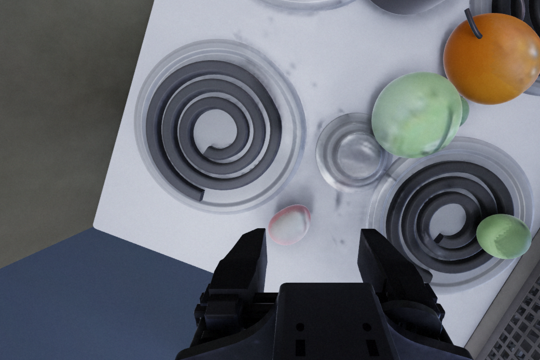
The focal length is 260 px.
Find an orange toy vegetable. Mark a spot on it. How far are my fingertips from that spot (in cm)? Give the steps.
Where the fingertips would meet: pixel (313, 248), depth ≈ 14.6 cm
Orange toy vegetable: pixel (502, 55), depth ≈ 14.1 cm
Ahead = object depth - fingertip depth = 14.1 - 14.6 = -0.5 cm
Right of the fingertips ≈ 10.4 cm
Down from the fingertips ≈ -10.7 cm
Total distance = sqrt(ahead^2 + right^2 + down^2) = sqrt((-0.5)^2 + 10.4^2 + (-10.7)^2) = 14.9 cm
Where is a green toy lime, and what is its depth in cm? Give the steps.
Pixel: (506, 232)
Opposite edges: (503, 214), (503, 258)
Size in the image = 258 - 214 = 44 px
Real size ≈ 3.0 cm
Depth = focal length * real size / size in the image = 260 * 3.0 / 44 = 17.7 cm
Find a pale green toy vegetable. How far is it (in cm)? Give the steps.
Pixel: (411, 117)
Opposite edges: (387, 85), (447, 145)
Size in the image = sqrt((447 - 387)^2 + (145 - 85)^2) = 85 px
Real size ≈ 5.1 cm
Depth = focal length * real size / size in the image = 260 * 5.1 / 85 = 15.6 cm
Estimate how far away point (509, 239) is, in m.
0.163
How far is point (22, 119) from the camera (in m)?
0.127
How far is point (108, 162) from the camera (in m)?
0.201
